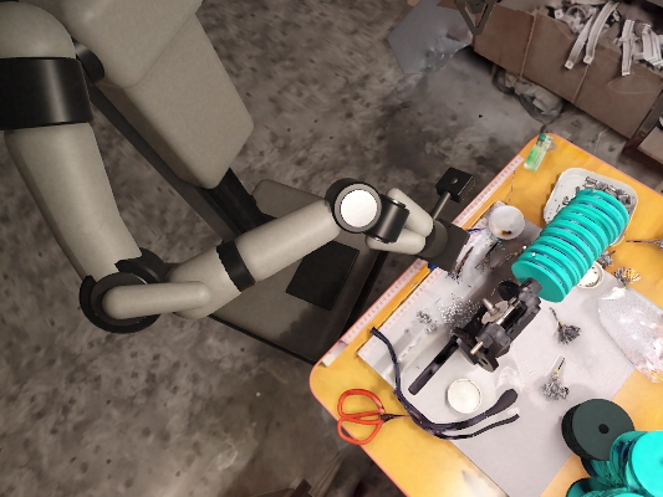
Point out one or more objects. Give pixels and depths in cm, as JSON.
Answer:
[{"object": "black winding machine", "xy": [518, 313], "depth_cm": 60.8}, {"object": "plastic bag", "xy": [659, 357], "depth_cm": 69.5}, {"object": "white cap", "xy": [469, 399], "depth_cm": 73.0}]

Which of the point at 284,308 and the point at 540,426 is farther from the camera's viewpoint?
the point at 284,308

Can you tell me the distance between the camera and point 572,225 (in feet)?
2.010

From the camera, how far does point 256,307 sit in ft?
4.515

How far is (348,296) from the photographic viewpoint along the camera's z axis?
134.4 cm

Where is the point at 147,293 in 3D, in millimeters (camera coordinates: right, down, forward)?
(-197, 49, 518)

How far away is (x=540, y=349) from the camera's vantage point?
74.0 centimetres

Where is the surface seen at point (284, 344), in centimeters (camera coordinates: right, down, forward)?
(-13.1, 27.0, 133.5)

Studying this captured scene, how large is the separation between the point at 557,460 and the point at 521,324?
23.6cm

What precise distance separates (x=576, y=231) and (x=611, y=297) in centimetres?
20.8

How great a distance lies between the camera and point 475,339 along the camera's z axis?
636mm

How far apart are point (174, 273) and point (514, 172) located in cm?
65.6

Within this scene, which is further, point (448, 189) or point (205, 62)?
point (205, 62)

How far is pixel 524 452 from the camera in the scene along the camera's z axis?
687mm

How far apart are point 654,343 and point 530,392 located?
0.204 metres

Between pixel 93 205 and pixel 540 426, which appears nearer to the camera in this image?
pixel 93 205

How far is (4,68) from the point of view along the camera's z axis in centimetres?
44.2

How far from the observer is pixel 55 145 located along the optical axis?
47.3 cm
